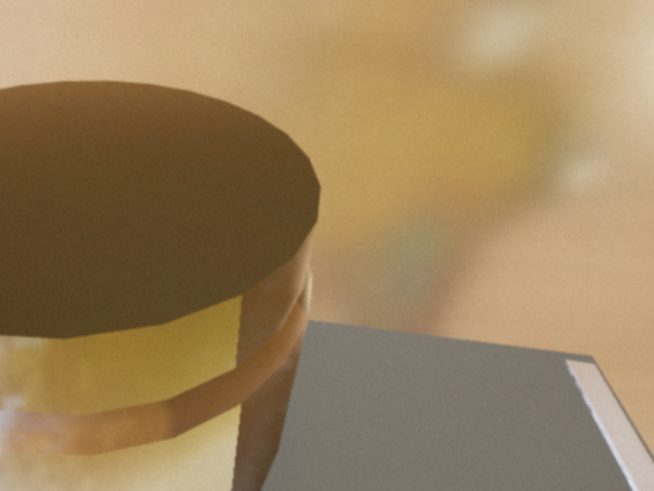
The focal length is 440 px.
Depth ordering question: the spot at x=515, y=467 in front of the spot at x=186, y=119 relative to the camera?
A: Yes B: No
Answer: B
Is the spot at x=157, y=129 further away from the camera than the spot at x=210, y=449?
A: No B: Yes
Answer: B
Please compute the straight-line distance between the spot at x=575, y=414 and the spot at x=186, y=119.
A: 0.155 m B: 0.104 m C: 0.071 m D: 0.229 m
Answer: A
